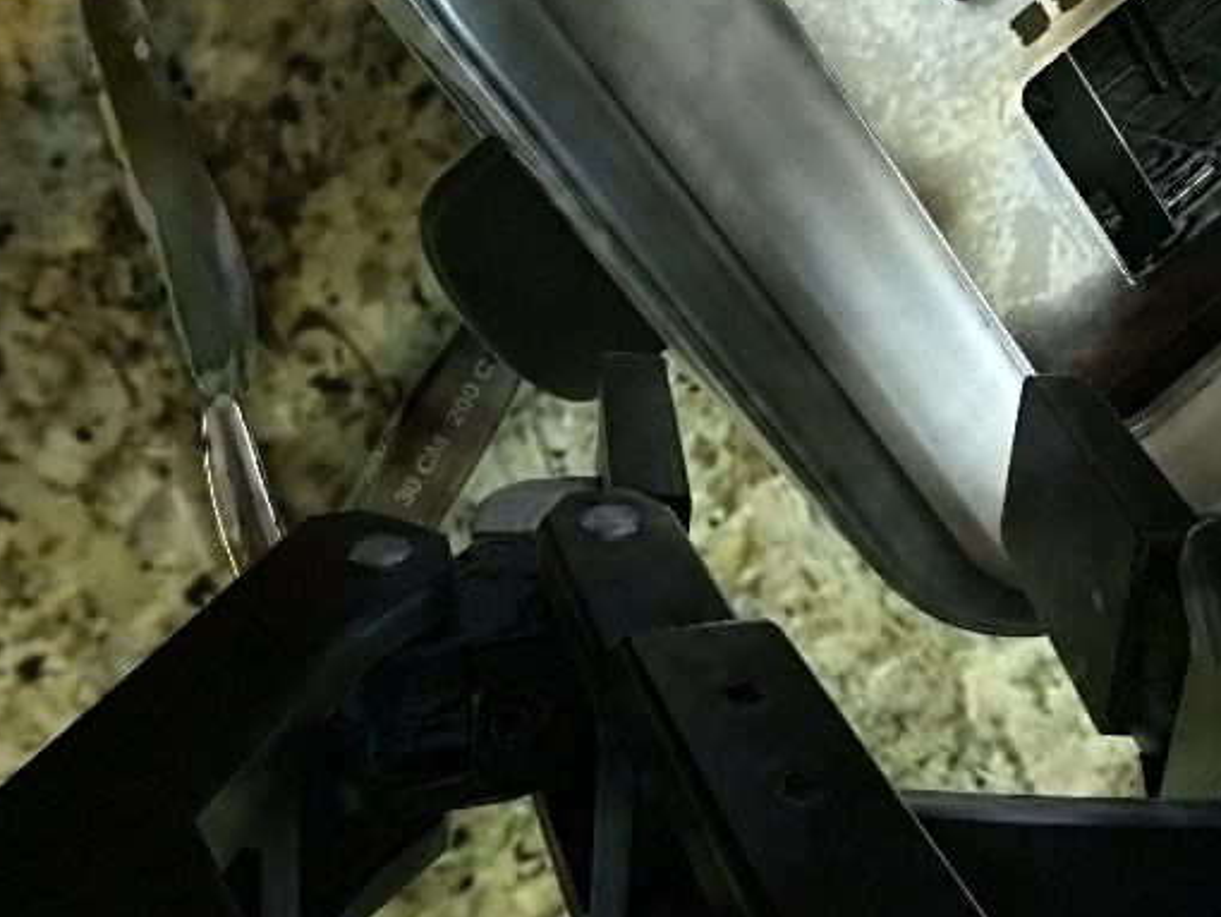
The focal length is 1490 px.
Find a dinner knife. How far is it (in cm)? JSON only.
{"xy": [132, 82], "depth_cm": 35.4}
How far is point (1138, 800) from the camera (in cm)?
9.7
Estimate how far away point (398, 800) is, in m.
0.116
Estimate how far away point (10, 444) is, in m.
0.372
